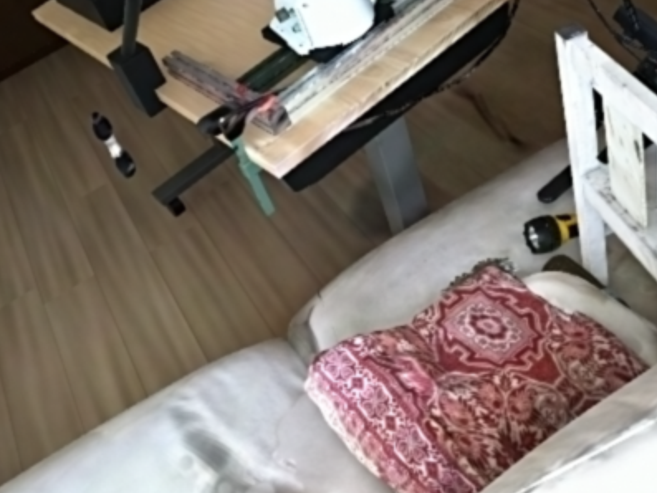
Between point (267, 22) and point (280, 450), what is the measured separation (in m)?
0.893

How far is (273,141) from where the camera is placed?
1278mm

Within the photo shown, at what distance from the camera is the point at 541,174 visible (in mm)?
1465

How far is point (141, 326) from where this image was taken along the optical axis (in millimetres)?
2145

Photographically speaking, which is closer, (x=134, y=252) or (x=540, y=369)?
(x=540, y=369)

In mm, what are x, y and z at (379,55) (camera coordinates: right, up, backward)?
(93, 351, -1364)

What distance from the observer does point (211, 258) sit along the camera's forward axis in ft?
7.416

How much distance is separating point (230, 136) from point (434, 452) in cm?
61.7

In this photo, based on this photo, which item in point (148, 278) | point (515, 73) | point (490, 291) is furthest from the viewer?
point (515, 73)

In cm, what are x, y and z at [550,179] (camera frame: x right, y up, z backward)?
(43.2, 13.0, -144.9)

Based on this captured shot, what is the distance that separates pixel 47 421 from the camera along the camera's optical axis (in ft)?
6.557

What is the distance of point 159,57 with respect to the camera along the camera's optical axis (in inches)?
63.59

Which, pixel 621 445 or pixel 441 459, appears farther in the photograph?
pixel 441 459

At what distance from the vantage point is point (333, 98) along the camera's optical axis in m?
1.314

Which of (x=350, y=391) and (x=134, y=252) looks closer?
(x=350, y=391)

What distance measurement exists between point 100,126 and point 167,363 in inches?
45.11

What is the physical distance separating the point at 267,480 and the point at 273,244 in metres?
1.062

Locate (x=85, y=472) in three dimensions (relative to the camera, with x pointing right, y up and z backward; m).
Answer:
(-0.443, -0.410, -1.298)

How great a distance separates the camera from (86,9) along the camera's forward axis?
180.0 cm

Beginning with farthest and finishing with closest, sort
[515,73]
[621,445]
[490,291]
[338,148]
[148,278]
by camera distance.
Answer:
[515,73] > [148,278] > [338,148] > [490,291] > [621,445]

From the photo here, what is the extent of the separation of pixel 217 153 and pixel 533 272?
134.7cm

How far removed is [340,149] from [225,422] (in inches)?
21.22

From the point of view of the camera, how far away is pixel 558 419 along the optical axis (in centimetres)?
108.2
